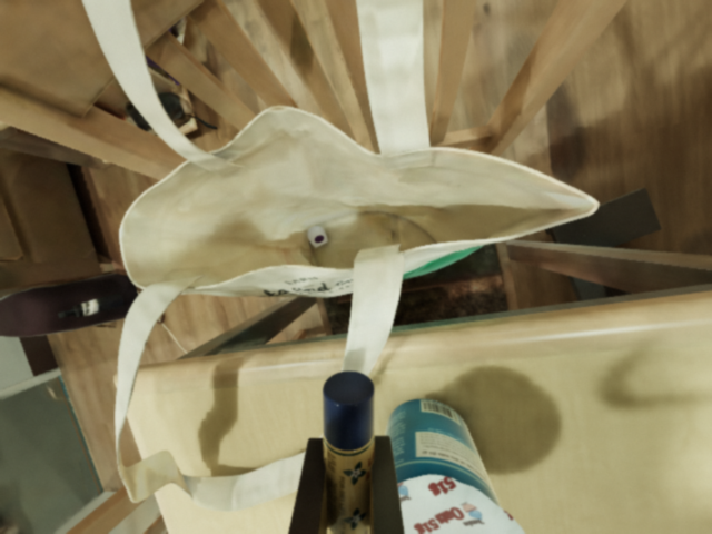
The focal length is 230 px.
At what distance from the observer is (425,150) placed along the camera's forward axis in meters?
0.14

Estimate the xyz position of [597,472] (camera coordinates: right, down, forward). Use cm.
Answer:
(19.7, 16.7, 18.9)

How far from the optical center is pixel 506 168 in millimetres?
146

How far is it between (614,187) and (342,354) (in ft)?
3.61

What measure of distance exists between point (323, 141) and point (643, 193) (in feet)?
3.43

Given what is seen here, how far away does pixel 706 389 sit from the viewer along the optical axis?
0.17 meters

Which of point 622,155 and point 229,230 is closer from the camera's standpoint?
point 229,230

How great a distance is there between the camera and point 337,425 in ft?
0.21

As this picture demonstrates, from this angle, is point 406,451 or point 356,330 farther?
point 406,451

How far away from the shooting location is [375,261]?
0.14 metres

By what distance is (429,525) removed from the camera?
136mm

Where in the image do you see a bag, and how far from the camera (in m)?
[363,207], 0.476 m

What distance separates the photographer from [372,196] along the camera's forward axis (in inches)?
14.93

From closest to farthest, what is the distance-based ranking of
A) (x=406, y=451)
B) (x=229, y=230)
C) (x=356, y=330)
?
(x=356, y=330)
(x=406, y=451)
(x=229, y=230)

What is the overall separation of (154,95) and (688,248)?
4.471ft

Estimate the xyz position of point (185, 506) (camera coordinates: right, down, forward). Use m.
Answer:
(-0.218, 0.306, 0.297)

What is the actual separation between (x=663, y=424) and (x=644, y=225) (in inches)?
35.34

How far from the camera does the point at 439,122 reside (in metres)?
0.33
